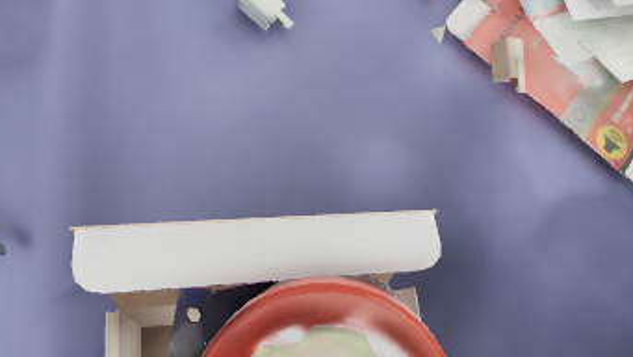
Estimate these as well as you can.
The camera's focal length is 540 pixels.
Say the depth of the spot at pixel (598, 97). ~24.5cm
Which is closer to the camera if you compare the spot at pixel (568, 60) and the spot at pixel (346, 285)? the spot at pixel (346, 285)
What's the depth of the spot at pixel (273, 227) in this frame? ~11.6cm
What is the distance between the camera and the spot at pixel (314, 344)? ~9.8cm
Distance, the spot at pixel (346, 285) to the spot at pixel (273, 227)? ~2.4cm
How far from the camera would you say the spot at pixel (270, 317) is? ~9.8cm
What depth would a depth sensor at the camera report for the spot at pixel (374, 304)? ~9.8cm
